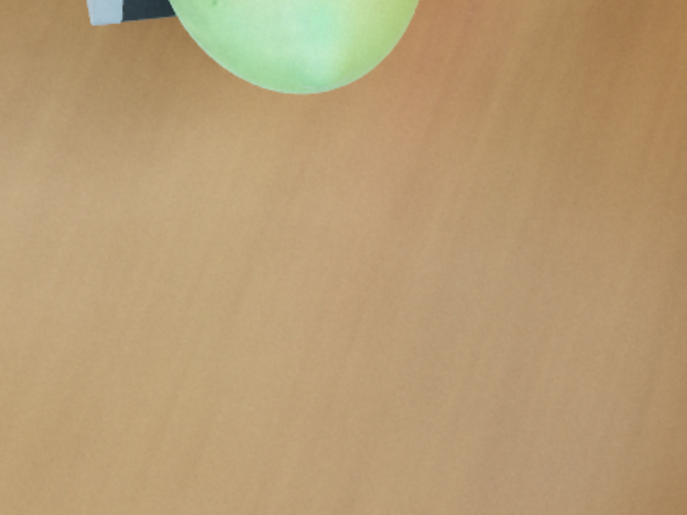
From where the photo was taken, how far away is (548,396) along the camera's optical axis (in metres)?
0.671

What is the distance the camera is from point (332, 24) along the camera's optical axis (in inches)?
25.20

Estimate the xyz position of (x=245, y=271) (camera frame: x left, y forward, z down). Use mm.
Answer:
(17, 683, 2)

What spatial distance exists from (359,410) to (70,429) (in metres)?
0.049

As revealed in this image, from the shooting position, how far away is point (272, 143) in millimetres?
700

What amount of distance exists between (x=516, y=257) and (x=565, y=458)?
42 millimetres

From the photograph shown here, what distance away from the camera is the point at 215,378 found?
2.197 feet

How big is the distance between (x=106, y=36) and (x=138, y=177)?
1.29 inches

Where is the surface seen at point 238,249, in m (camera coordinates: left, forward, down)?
(0.018, 0.686, -0.001)

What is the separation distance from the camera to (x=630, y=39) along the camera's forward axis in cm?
71.9

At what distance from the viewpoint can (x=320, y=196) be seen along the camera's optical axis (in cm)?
69.4

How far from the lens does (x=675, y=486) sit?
662 millimetres

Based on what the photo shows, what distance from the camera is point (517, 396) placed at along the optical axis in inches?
26.41

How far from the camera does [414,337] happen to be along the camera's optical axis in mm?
677

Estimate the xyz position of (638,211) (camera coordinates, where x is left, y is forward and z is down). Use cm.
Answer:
(-5.2, 69.6, -0.8)

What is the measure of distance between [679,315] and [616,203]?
0.085ft
